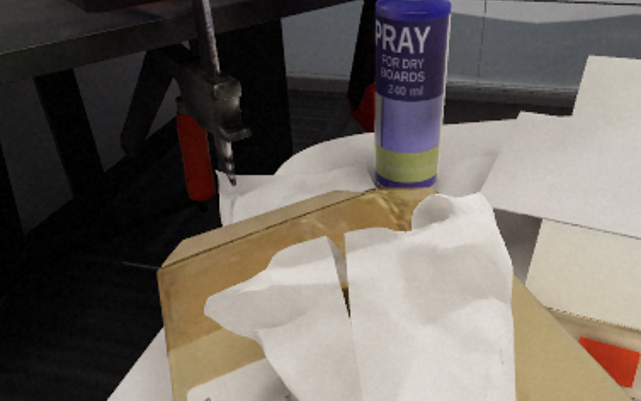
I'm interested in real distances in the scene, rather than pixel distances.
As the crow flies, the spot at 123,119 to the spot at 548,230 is 67.9 inches.
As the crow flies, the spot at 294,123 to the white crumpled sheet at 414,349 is 83.8 inches.
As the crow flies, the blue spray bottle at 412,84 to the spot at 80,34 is 8.2 inches.
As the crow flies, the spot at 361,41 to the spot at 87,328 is 42.3 inches.
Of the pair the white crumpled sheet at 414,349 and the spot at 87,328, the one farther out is the spot at 87,328.
